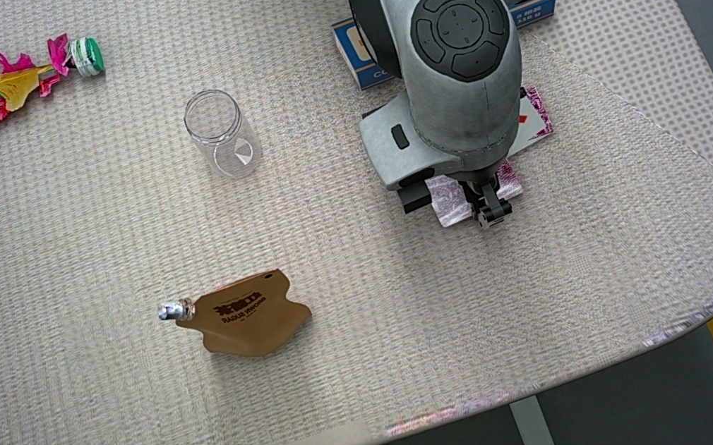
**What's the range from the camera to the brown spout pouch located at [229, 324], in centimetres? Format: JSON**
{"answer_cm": 93.6}

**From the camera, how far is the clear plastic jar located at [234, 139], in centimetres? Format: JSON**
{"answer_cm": 103.0}

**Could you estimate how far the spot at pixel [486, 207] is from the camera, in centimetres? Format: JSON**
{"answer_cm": 96.7}

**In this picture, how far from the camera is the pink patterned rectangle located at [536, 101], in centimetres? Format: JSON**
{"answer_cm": 109.7}

